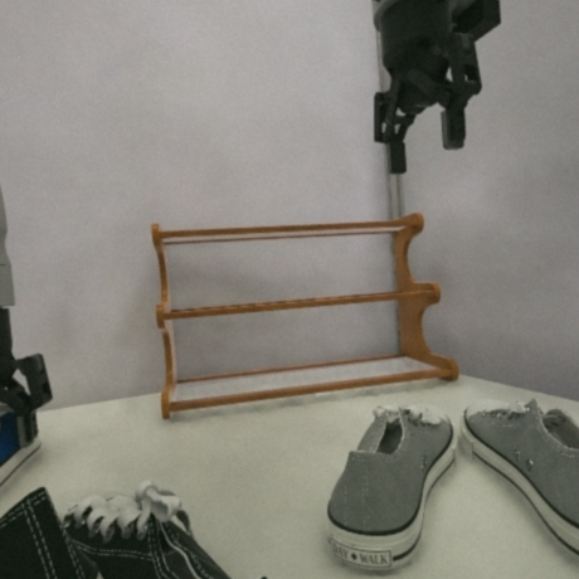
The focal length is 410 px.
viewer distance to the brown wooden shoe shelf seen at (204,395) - 0.662 meters
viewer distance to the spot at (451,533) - 0.295 meters
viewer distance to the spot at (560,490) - 0.274 meters
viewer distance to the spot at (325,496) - 0.359 meters
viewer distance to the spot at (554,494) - 0.278 meters
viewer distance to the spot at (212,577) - 0.195 meters
